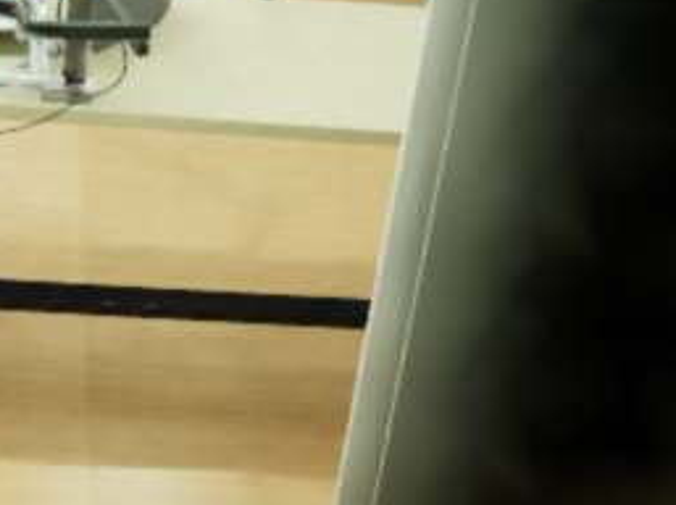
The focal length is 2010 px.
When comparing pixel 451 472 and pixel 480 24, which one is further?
pixel 451 472

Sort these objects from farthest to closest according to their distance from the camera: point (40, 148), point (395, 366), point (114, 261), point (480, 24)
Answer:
point (40, 148), point (114, 261), point (395, 366), point (480, 24)

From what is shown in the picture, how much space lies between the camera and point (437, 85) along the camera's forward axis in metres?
3.167

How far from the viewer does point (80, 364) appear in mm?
4243

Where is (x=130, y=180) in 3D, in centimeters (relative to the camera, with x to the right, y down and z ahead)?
(-51.4, -17.9, 496.4)

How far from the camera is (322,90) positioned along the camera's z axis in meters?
3.861

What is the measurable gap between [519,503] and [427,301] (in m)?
0.479

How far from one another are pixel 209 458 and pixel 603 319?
0.969 m

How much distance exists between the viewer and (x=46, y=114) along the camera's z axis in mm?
3642

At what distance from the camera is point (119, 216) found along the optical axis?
480.0cm

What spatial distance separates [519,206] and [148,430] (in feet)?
3.684

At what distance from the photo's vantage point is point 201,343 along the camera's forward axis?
438.5cm

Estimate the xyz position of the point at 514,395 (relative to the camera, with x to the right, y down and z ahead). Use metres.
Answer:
(0.305, 0.248, 3.501)

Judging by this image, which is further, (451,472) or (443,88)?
(451,472)

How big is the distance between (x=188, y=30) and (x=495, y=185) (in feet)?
3.250

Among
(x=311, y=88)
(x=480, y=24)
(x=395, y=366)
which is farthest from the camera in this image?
(x=311, y=88)

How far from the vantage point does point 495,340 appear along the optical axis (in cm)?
343.5

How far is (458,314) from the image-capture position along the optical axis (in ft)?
11.148

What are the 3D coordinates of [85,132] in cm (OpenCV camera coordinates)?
(-64.8, -30.7, 514.3)

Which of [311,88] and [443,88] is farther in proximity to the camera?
[311,88]

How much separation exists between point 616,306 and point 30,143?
2.077 meters

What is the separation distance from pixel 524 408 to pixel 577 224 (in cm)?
37.4

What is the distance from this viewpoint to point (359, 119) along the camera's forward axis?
3.772m
